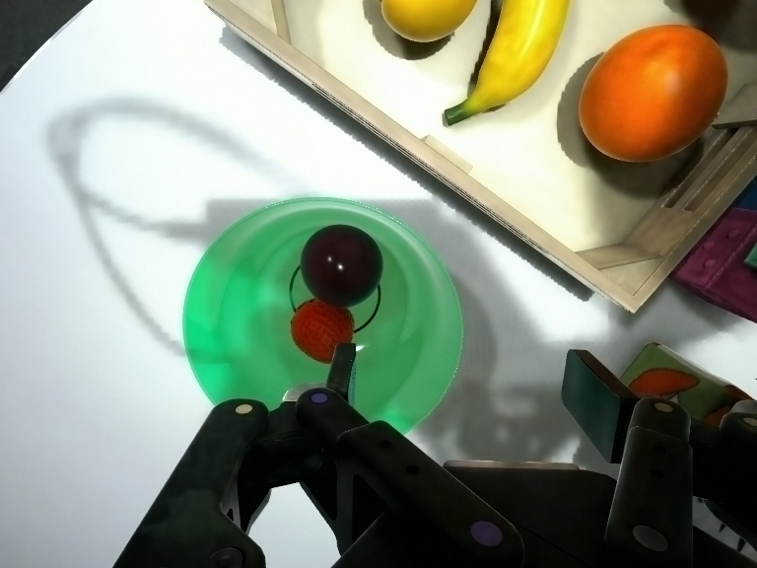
Relative to the gripper, is the orange fruit @ [651, 76] on the left? True or false? -> False.
please estimate depth for the yellow banana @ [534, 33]
(in inches) Reply in plain English. -> From the look of it, the yellow banana is 9 inches from the camera.
how much to nudge the hand left or right for the dark purple round fruit @ [340, 255]
(in inches) Reply in plain English. -> I need to move sideways to line up with the dark purple round fruit @ [340, 255], and the move is 2 inches left.
lateral/vertical alignment correction for the yellow banana
(in inches) Reply in plain English. -> Centering the claw on the yellow banana means moving it 2 inches right and 6 inches up.
how much do we translate the arm in the plane normal to the approach direction to target the surface at [21, 430]
(in inches) Reply in plain English. -> Depth aside, aligning with the surface at [21, 430] needs a move of 12 inches left and 5 inches down.
